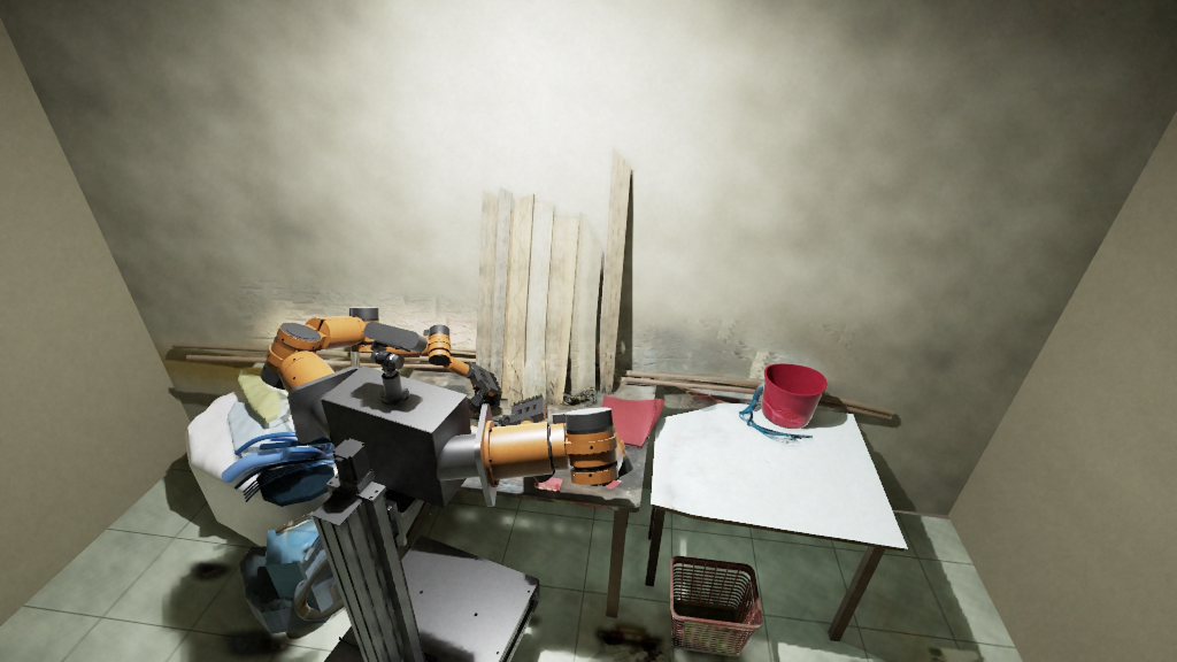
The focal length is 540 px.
Operator: What's the actual width of the red basket, in meters? Just the number.
Robot: 0.35
